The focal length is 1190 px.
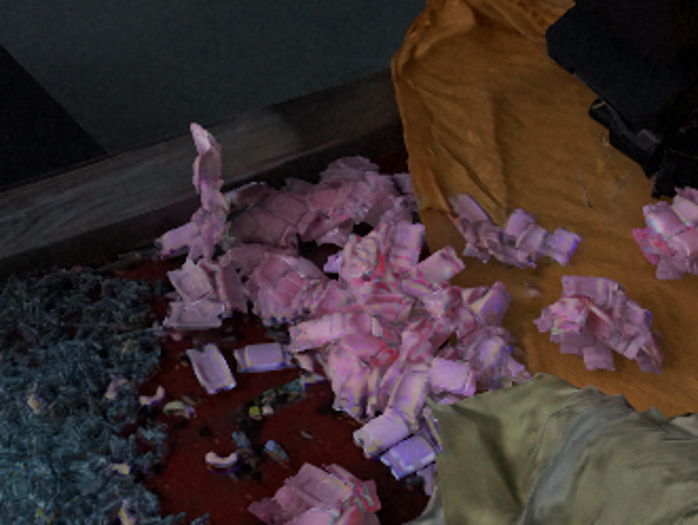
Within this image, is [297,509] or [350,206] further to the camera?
[350,206]

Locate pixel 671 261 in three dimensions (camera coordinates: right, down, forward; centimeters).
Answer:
(15.6, 0.0, 56.7)

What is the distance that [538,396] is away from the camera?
0.356 meters

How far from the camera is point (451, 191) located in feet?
1.924

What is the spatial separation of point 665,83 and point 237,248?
205 mm

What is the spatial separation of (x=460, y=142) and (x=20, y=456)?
27.9cm

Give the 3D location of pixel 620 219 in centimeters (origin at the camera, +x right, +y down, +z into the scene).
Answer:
(13.9, -2.2, 60.2)

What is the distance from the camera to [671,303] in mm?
561

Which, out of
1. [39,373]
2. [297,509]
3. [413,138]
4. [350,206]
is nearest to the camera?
[297,509]

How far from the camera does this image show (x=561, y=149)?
63.8 centimetres

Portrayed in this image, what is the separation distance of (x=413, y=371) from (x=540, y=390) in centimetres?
13.9

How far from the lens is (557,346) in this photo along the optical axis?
535mm

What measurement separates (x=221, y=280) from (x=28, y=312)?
0.268 feet

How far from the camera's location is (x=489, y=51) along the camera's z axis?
660 millimetres

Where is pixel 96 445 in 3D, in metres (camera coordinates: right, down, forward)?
(-0.097, 0.070, 0.464)

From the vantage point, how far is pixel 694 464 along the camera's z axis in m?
0.279

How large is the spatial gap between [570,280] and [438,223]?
77 millimetres

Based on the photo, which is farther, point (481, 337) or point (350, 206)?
point (350, 206)

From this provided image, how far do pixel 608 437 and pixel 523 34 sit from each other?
0.402 meters

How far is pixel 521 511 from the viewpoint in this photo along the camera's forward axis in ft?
1.095

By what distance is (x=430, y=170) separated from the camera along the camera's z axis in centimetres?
58.8

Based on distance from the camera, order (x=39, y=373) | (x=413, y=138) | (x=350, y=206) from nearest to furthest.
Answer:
1. (x=39, y=373)
2. (x=350, y=206)
3. (x=413, y=138)

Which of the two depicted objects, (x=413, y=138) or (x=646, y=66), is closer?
(x=646, y=66)
